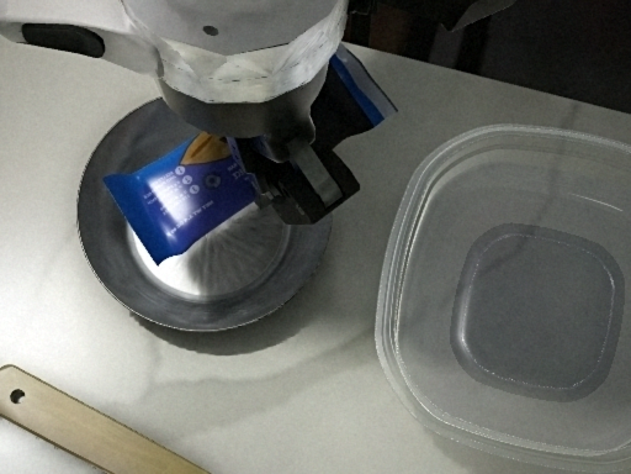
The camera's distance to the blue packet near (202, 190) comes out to 0.727 m.
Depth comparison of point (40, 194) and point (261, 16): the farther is point (40, 194).
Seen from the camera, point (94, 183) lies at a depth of 0.795 m.
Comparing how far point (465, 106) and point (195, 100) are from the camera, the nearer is point (195, 100).
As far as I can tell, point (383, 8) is 1.850 m from the camera.
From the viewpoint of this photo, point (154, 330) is 0.797 m away.
